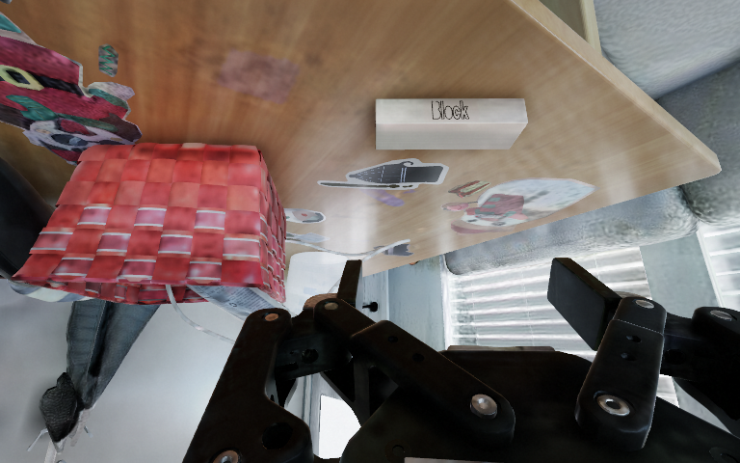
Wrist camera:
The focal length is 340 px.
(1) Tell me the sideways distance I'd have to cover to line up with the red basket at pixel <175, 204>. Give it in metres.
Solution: 0.152m left
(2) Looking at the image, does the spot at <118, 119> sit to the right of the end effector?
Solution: nope
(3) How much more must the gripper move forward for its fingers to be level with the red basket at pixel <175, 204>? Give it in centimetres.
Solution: approximately 2.9cm
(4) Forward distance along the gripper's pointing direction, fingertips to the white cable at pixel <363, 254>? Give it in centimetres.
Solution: approximately 23.0cm
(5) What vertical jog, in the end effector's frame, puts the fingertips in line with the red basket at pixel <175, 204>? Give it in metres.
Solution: 0.023m up
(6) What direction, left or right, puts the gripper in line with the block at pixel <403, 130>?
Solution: left
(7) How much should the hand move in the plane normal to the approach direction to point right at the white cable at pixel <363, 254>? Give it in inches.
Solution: 2.2in left; 3.7in down
